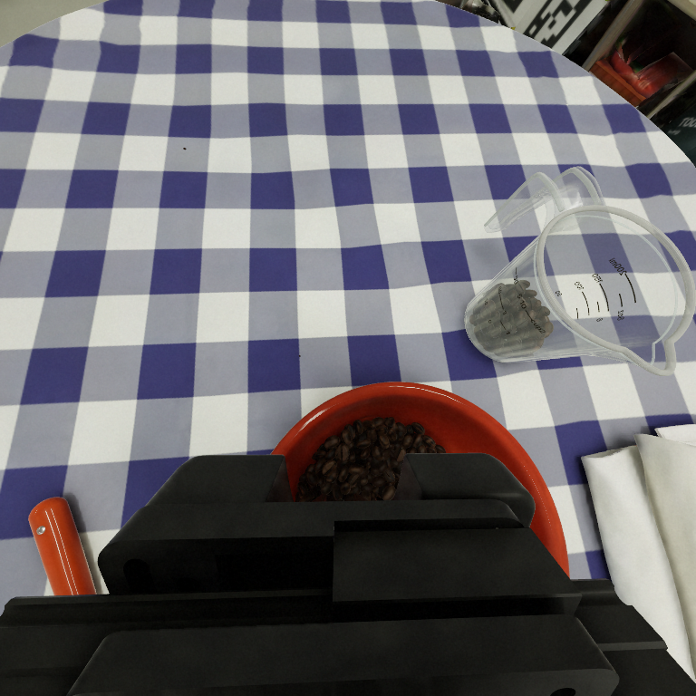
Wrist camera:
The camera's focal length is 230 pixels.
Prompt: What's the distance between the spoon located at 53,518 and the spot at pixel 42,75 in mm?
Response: 429 mm

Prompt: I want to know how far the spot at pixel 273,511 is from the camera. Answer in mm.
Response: 34 mm

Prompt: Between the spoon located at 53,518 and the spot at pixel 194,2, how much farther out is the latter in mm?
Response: 132 mm

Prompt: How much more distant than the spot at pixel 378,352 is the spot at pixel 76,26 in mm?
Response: 68 mm

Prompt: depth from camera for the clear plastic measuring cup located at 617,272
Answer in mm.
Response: 144 mm

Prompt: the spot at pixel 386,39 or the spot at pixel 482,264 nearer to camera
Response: the spot at pixel 482,264

